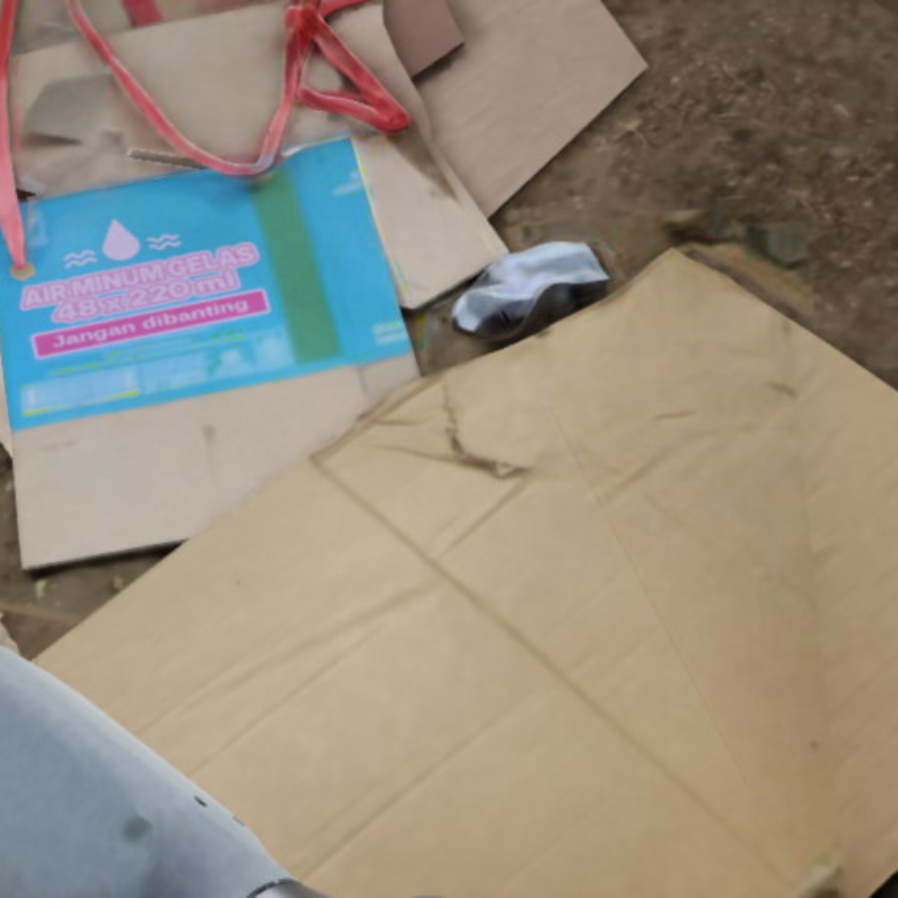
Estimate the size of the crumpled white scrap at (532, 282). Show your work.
Physical size: about 12.4 cm
Opposite edges: (452, 324), (592, 252)
Apparent size = sqrt((592 - 452)^2 + (324 - 252)^2) = 157 px
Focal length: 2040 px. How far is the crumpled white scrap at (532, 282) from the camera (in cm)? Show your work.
Depth = focal length * physical size / apparent size = 2040 * 12.4 / 157 = 161.1 cm
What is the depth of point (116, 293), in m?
1.616
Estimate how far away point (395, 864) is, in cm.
127.6
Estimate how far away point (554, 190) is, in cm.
164.6
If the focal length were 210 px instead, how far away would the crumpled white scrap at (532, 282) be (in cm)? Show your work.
Depth = focal length * physical size / apparent size = 210 * 12.4 / 157 = 16.6 cm
